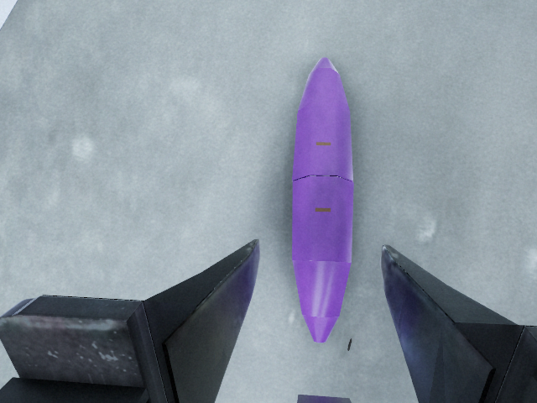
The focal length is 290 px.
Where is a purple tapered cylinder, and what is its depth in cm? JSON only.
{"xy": [316, 198], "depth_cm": 15.2}
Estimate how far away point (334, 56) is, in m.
0.21
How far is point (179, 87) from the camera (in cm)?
21.0
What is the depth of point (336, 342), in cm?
16.9
